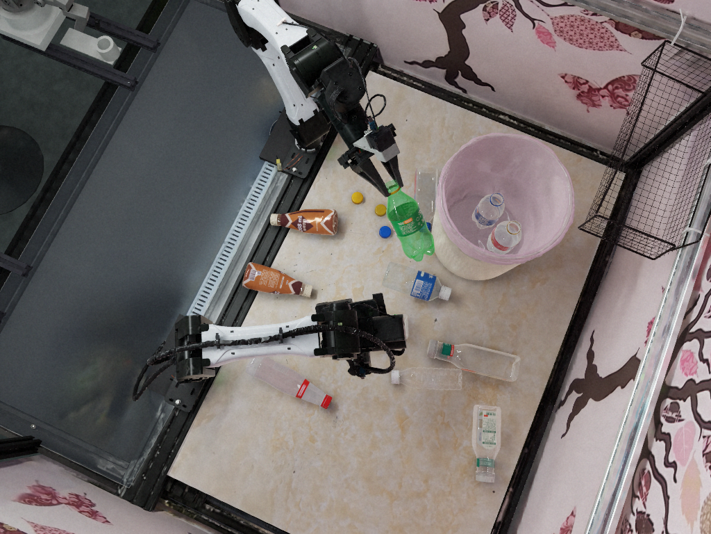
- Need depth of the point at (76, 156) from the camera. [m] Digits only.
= 1.44
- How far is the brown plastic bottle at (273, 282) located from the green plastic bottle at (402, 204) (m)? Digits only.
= 0.43
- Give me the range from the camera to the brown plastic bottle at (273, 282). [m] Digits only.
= 1.30
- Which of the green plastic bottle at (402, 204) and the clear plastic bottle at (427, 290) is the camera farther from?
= clear plastic bottle
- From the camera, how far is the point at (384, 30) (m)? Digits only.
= 1.43
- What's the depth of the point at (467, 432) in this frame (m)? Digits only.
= 1.28
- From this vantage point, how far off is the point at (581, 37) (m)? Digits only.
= 1.16
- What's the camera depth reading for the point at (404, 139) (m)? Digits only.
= 1.44
